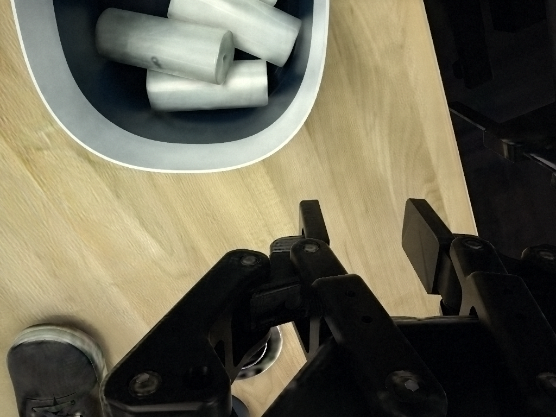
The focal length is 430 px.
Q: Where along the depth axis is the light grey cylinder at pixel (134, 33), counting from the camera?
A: approximately 26 cm
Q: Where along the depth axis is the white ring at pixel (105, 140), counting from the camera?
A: approximately 21 cm
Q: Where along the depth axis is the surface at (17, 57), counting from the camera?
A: approximately 30 cm
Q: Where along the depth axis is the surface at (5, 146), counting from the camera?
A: approximately 32 cm
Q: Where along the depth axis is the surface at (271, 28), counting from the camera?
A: approximately 26 cm
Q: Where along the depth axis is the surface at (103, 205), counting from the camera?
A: approximately 35 cm
